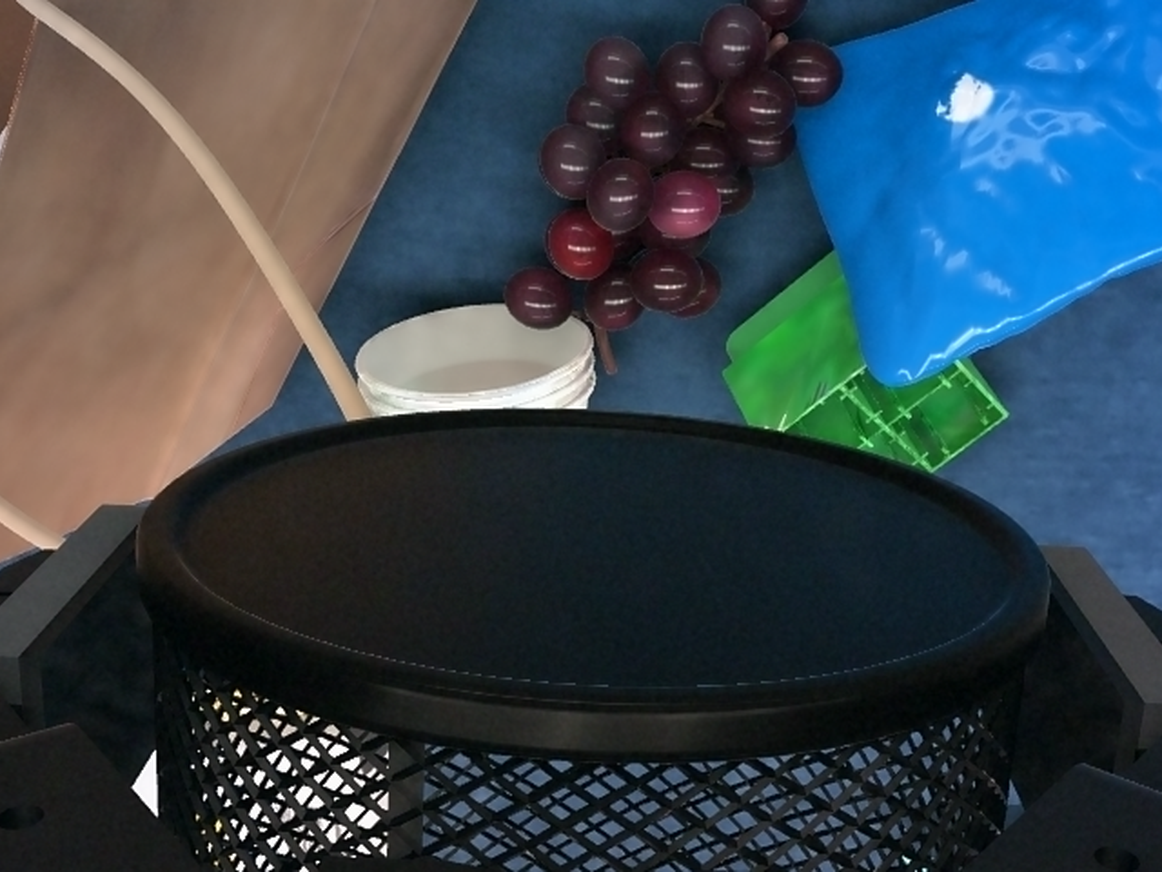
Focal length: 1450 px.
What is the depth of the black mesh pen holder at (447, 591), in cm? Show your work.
Physical size ≈ 6.9 cm
Edges: (152, 639), (1040, 639)
Size in pixels = 1040 - 152 = 888 px
Distance from the camera = focal length · physical size / size in pixels = 1450 · 6.9 / 888 = 11.3 cm
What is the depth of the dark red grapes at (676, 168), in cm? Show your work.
Physical size ≈ 6.5 cm
Edges: (566, 105), (744, 207)
Size in pixels = √((744 - 566)² + (207 - 105)²) = 205 px
Distance from the camera = focal length · physical size / size in pixels = 1450 · 6.5 / 205 = 46.0 cm
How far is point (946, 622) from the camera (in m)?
0.119
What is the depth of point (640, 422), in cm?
17.4
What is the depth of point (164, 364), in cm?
37.6
